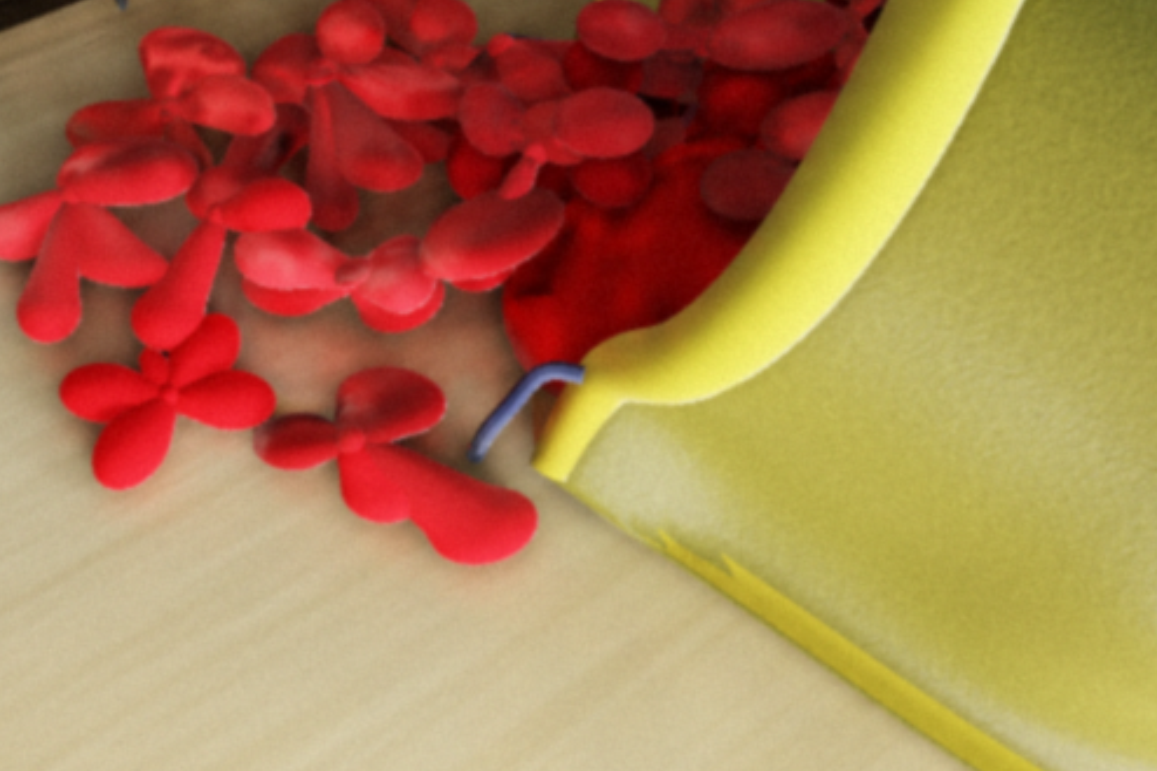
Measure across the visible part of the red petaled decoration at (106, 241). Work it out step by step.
Real span: about 7.7 cm
Edge pixels: (61, 166), (133, 285)
Apparent span = sqrt((133 - 61)^2 + (285 - 166)^2) = 139 px
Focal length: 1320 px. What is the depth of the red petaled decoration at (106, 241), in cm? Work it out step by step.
Depth = focal length * real span / apparent span = 1320 * 7.7 / 139 = 73.1 cm
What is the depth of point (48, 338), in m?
0.70
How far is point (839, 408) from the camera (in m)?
0.60
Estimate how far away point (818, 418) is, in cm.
60.9
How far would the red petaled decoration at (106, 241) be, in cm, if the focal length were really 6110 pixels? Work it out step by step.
Depth = focal length * real span / apparent span = 6110 * 7.7 / 139 = 338.5 cm
